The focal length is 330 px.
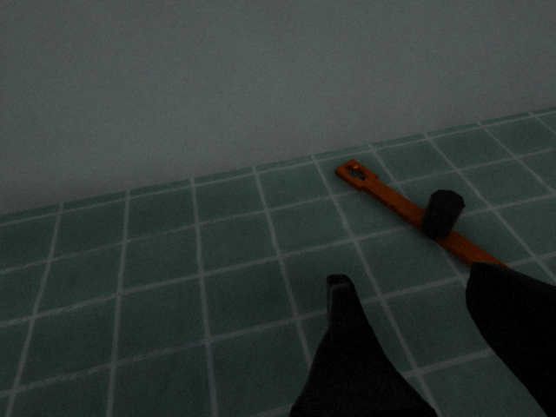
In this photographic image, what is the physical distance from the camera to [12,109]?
0.192 m

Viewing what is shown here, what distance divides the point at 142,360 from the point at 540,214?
9.80 inches

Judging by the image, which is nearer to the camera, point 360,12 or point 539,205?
point 360,12

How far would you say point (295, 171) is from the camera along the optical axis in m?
0.252

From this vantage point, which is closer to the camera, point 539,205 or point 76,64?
point 76,64

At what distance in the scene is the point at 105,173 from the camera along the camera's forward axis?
23.7 centimetres

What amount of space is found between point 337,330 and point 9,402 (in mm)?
174

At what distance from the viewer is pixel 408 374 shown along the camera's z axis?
0.156 metres

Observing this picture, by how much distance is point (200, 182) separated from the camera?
0.822 feet

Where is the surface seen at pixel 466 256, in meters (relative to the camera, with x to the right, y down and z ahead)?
(0.106, 0.027, 0.188)

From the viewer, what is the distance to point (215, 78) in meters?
0.205

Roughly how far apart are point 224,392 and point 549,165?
262 millimetres

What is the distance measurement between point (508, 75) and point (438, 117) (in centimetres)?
5.6

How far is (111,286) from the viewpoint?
19.5cm

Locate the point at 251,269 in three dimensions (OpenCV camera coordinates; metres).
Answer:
(-0.016, 0.036, 0.197)

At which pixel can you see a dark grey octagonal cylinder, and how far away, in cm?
(441,210), 18.2 cm

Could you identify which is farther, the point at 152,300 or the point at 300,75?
the point at 300,75

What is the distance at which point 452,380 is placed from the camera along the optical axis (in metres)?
0.153
